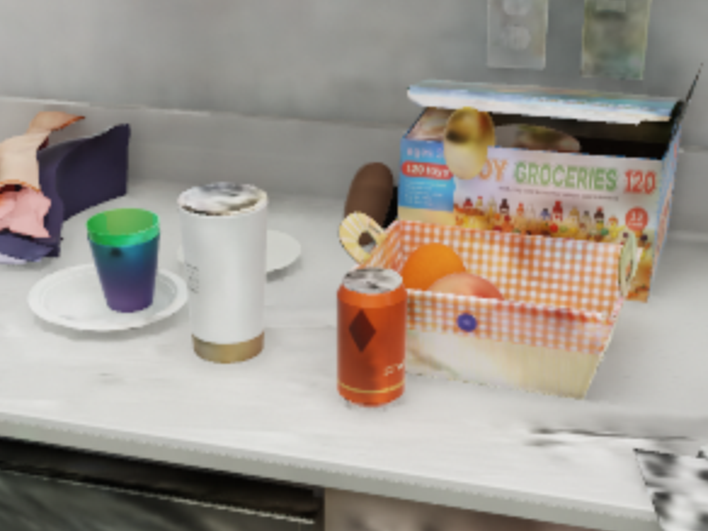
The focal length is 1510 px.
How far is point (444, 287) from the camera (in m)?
1.458
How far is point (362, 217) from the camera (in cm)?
153.3
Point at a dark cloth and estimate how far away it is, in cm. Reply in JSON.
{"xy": [95, 183], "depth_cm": 191.3}
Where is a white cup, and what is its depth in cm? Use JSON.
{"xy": [224, 321], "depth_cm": 149.6}
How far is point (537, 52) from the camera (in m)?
1.735
